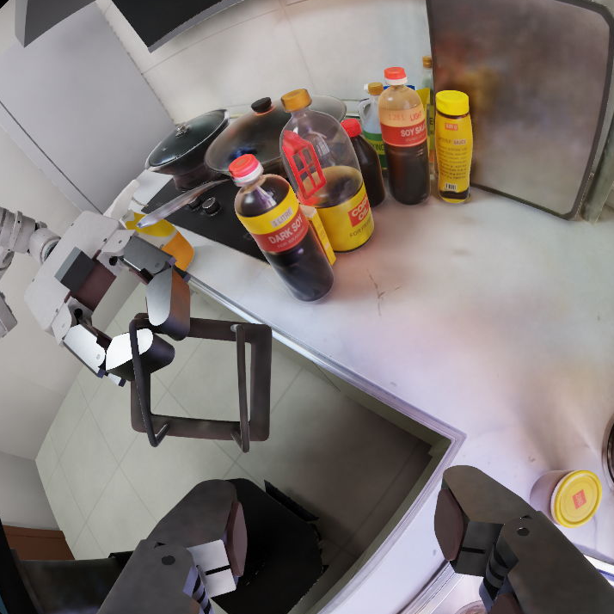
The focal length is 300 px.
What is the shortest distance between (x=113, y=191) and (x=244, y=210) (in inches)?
49.60

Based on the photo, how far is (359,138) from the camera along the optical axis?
0.46m

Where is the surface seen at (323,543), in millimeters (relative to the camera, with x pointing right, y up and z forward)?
(53, -801, 796)

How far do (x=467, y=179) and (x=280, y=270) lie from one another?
1.249 ft

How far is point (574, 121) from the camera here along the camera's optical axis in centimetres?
27.5

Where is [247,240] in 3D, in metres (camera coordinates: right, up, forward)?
(-0.129, 0.144, 0.629)

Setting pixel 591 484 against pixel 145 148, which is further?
pixel 145 148

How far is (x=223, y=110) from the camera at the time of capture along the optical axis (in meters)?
0.80

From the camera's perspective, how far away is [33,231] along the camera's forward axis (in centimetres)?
35.0

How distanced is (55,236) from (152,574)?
1.525 ft

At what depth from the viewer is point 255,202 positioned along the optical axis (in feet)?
1.08

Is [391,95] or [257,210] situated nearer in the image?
[257,210]

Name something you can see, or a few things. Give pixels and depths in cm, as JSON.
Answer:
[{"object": "black stand", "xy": [236, 432], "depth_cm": 27.0}, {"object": "large clear oil bottle", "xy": [345, 203], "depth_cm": 43.2}, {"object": "wok", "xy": [150, 217], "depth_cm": 43.7}, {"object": "dark sauce bottle", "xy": [285, 217], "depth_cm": 35.0}, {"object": "soy sauce bottle", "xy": [402, 183], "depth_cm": 49.7}]

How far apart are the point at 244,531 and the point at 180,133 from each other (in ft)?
3.03

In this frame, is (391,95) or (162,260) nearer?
(162,260)

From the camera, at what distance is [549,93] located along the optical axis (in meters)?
0.27

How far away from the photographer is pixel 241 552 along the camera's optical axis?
9.6 cm

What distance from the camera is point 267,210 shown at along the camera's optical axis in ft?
1.09
